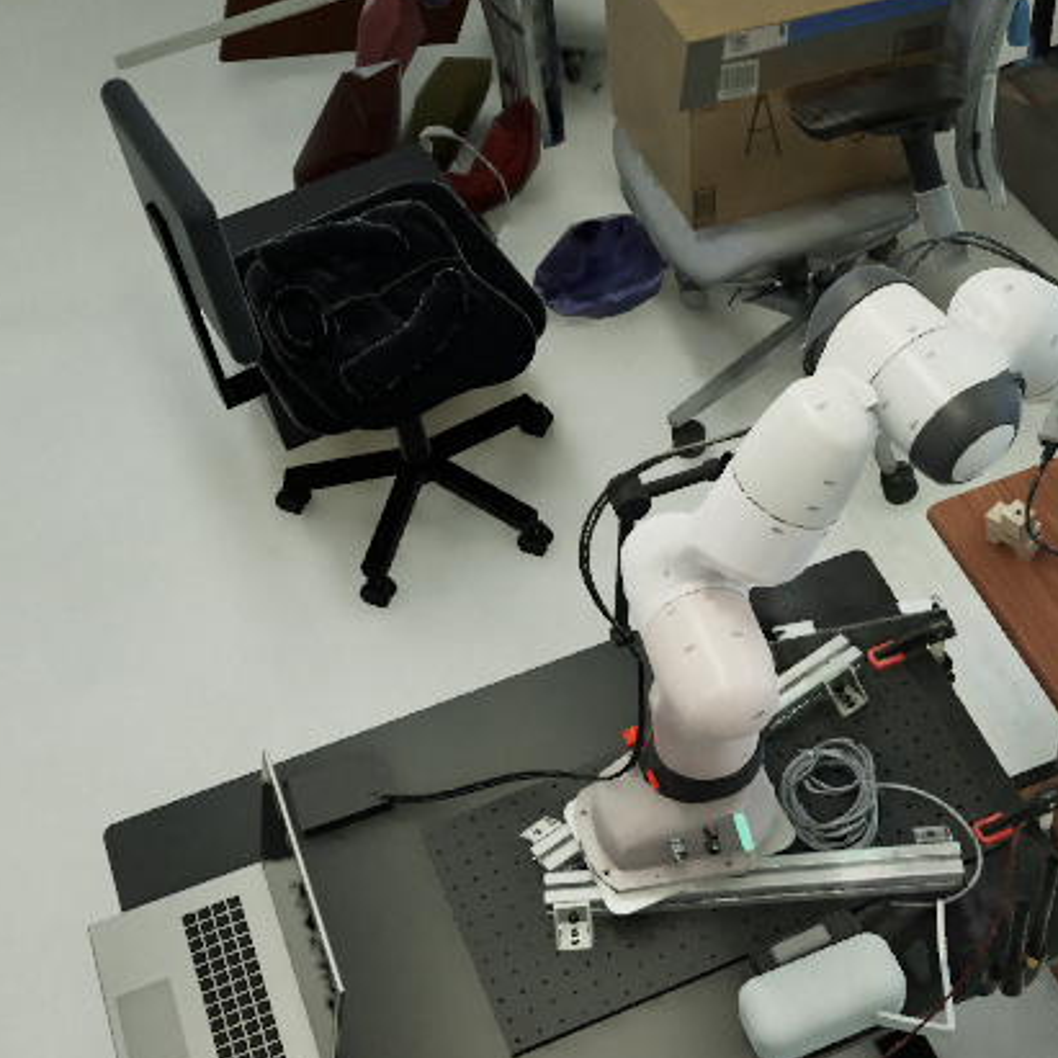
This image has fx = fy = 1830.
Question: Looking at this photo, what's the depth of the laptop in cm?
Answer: Its depth is about 202 centimetres.

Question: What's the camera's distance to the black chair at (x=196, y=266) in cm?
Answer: Somewhere near 263 centimetres.

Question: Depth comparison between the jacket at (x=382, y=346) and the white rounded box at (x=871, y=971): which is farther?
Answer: The jacket is more distant.

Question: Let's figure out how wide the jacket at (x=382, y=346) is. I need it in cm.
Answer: Maybe 35 centimetres.

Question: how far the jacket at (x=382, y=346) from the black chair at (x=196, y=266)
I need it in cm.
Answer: Straight line: 33 centimetres.

